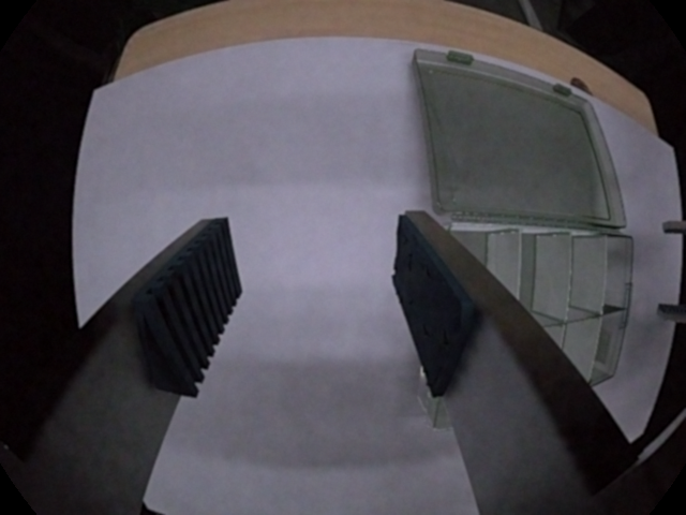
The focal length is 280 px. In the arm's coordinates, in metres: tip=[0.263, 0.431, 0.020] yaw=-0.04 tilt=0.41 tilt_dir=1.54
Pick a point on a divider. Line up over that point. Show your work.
Divider: at (595, 270)
Spot straight below the gripper: (325, 248)
Error right in the picture ≈ 0.210 m
Error up in the picture ≈ -0.022 m
Picture right, in the arm's axes = (cos(yaw), sin(yaw)) = (cos(-0.04), sin(-0.04)) = (0.999, -0.040)
Picture up, in the arm's axes = (-sin(yaw), cos(yaw)) = (0.040, 0.999)
Move = error right · picture right + error up · picture up = 0.210 · (0.999, -0.040) + (-0.022) · (0.040, 0.999) = (0.209, -0.030) m
Target = tip + move = (0.263, 0.431) + (0.209, -0.030) = (0.472, 0.401) m
Length of the move = √(0.209² + (-0.030)²) = 0.211 m
Already lined up (within 0.02 m)? 0.211 ≥ 0.02, so no
